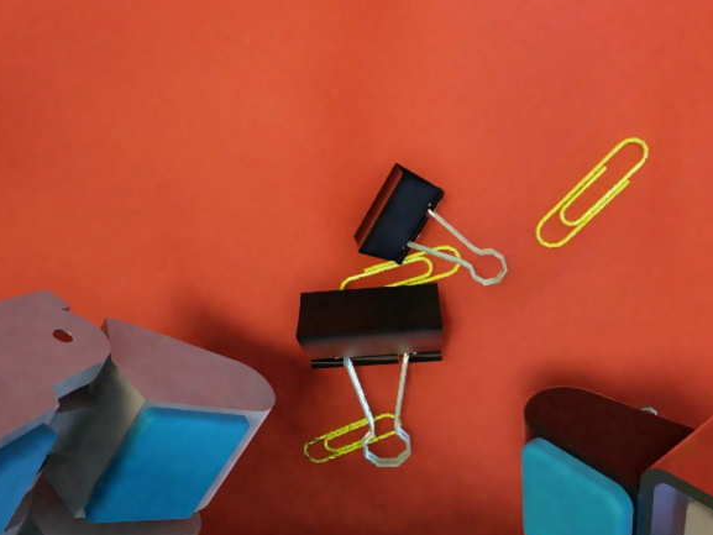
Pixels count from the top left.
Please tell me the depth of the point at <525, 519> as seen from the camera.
Approximately 3.8 in.
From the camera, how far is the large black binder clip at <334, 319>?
4.6 in from the camera.
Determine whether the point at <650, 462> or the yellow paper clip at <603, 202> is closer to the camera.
Going with the point at <650, 462>.
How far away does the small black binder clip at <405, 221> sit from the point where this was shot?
Close to 4.4 in.
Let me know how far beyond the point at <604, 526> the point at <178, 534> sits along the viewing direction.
It's 1.0 in farther away.
